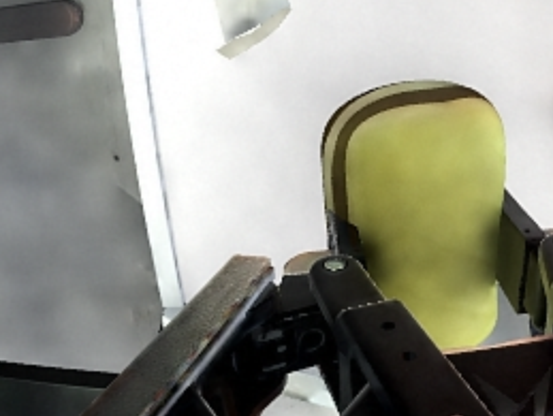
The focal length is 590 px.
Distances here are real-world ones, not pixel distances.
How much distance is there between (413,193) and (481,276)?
0.106 feet

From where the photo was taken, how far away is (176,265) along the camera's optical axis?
22.3cm

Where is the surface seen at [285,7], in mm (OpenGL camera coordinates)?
(2, 65, -183)

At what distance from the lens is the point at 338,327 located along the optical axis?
10.5 cm

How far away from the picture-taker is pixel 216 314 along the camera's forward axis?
10.4cm

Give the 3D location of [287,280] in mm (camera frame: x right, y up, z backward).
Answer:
(2, -16, -132)

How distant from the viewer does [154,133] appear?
20.1cm

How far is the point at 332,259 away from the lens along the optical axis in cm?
12.6

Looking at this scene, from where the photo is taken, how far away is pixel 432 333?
0.153 metres

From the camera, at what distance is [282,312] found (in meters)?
0.120

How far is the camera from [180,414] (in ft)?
0.281

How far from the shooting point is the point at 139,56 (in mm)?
188

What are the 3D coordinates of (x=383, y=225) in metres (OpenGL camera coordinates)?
(0.026, -0.004, -0.141)
